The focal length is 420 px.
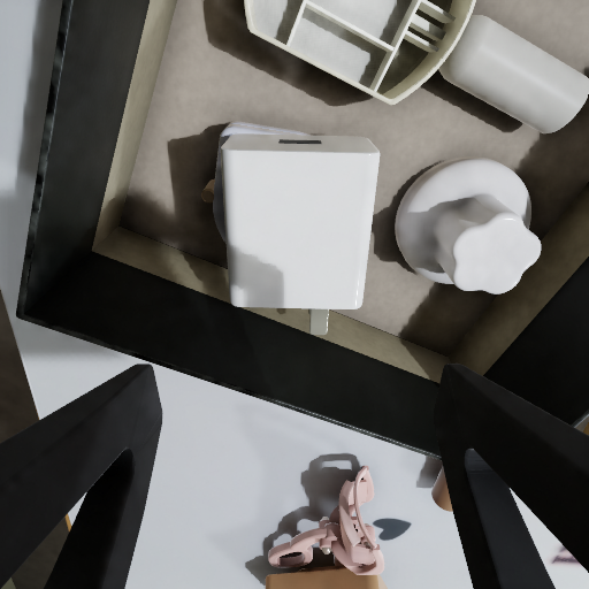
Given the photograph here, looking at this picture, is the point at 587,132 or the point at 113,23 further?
the point at 587,132

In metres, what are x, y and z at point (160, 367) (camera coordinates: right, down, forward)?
(-0.067, 0.036, 0.207)

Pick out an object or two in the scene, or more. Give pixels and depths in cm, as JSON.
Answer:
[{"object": "white charger plug", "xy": [297, 191], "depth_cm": 11.6}, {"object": "pink clamp", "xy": [330, 537], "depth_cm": 23.8}, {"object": "white round-based knob", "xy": [472, 212], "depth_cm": 13.9}]

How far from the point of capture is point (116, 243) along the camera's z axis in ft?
0.516

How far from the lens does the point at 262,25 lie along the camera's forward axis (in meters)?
0.124

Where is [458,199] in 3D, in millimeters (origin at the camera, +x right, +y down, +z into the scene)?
(58, -33, 147)

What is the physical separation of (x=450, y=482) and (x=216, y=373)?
0.071 meters

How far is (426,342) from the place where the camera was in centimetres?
19.6

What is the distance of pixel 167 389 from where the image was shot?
214mm

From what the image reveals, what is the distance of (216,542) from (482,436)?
0.906 ft

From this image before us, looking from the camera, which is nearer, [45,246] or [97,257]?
[45,246]

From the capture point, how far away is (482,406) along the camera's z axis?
0.061m

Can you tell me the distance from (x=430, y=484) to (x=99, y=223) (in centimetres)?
23.0

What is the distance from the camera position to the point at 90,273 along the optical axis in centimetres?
13.6

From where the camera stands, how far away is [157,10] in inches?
4.66

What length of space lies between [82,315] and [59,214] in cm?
2.9

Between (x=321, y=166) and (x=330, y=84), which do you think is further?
(x=330, y=84)

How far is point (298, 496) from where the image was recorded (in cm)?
25.7
